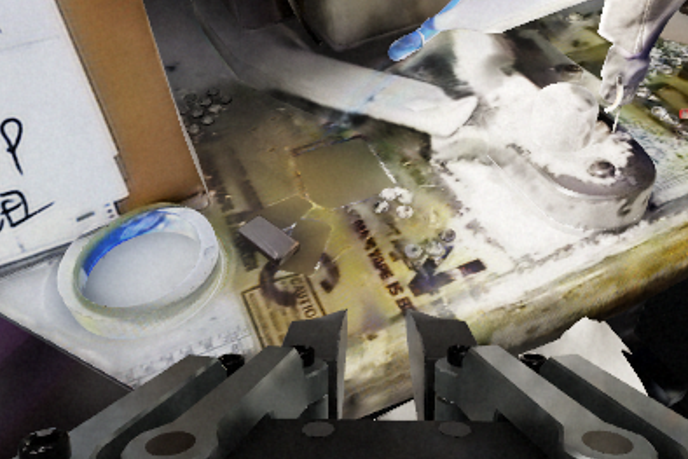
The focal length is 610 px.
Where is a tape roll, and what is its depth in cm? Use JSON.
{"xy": [91, 243], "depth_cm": 36.4}
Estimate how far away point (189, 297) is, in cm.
33.2
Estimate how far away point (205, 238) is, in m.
0.357
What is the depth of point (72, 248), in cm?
35.7
